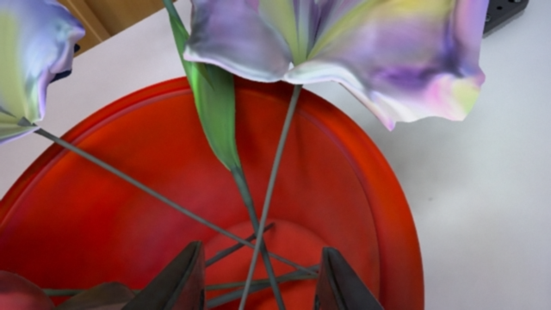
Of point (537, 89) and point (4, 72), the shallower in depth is point (4, 72).
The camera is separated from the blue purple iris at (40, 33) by 18.0 centimetres.
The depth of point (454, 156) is 30.3 centimetres.
